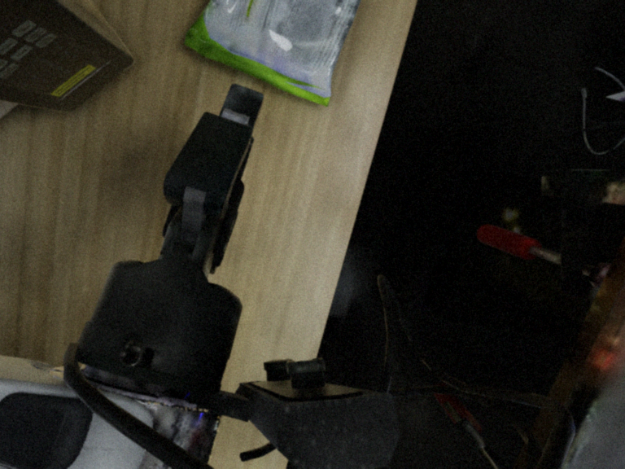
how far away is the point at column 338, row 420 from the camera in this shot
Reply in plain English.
12 cm, roughly.
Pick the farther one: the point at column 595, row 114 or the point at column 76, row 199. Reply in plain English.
It's the point at column 595, row 114.
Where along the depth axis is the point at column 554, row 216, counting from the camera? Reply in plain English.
Close to 99 cm.
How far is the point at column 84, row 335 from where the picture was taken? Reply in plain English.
It's roughly 15 cm from the lens.
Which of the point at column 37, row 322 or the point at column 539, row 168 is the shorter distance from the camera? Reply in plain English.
The point at column 37, row 322 is nearer the lens.
